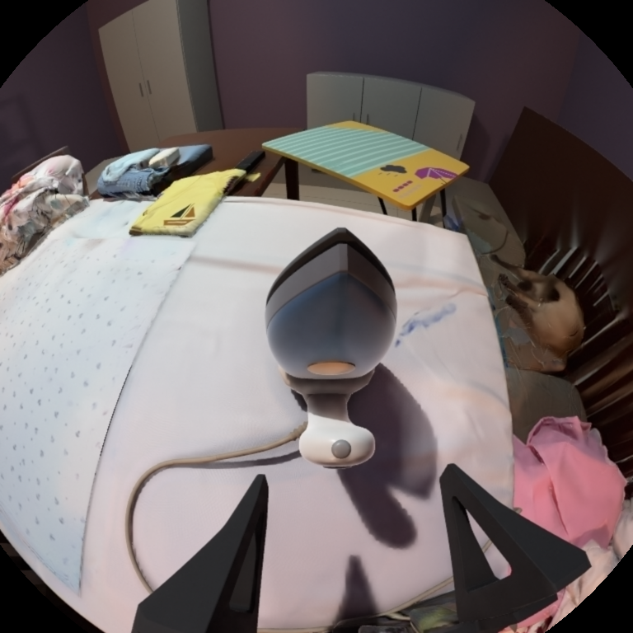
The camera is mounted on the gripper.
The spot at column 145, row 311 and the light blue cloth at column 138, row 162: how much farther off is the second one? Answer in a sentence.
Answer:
The difference in camera distance, the light blue cloth at column 138, row 162 minus the spot at column 145, row 311, is 7 inches.
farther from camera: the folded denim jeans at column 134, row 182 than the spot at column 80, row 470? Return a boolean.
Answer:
True
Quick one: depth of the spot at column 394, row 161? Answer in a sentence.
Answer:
The camera depth at the spot at column 394, row 161 is 22 inches.
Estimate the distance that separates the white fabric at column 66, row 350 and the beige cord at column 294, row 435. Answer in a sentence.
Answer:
The direct distance between the white fabric at column 66, row 350 and the beige cord at column 294, row 435 works out to 13 inches.
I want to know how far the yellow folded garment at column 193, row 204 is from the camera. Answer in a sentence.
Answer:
The picture puts the yellow folded garment at column 193, row 204 at a depth of 16 inches.
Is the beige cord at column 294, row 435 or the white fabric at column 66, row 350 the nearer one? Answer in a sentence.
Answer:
Between the beige cord at column 294, row 435 and the white fabric at column 66, row 350, the one more in the foreground is the beige cord.
